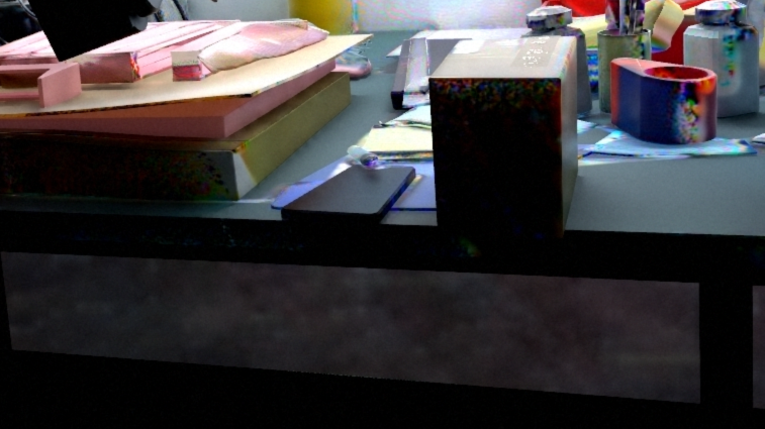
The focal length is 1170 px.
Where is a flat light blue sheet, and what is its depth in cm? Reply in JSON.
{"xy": [721, 146], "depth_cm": 128.1}
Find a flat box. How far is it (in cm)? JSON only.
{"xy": [33, 169], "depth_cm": 130.1}
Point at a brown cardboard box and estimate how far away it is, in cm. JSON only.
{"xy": [508, 107], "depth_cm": 102.5}
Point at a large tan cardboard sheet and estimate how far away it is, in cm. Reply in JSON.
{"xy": [210, 86], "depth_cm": 139.8}
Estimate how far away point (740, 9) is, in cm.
141.1
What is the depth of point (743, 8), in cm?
141.4
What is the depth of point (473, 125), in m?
1.04
